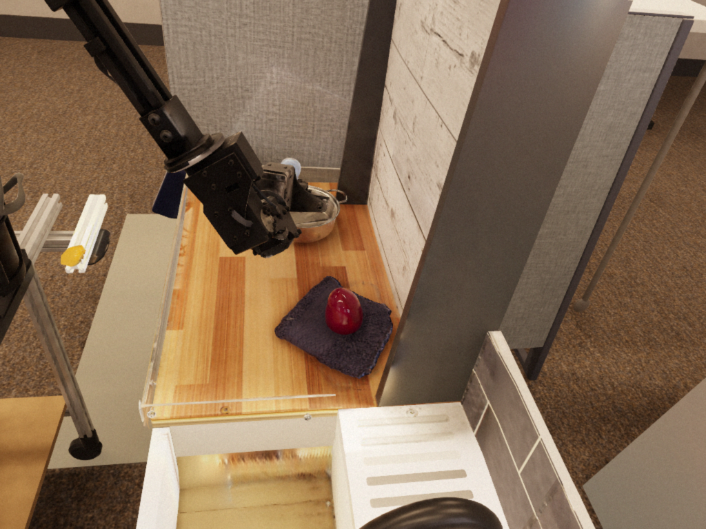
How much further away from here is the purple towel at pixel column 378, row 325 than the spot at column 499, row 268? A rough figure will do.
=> 0.16 m
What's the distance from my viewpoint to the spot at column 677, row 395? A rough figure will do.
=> 1.23 m
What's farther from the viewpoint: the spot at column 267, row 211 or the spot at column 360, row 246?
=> The spot at column 360, row 246
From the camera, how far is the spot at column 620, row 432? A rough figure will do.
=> 1.13 m
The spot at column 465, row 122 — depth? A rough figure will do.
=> 0.31 m
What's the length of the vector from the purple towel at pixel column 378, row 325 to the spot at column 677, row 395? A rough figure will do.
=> 1.02 m
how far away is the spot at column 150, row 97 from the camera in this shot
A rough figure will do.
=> 0.36 m
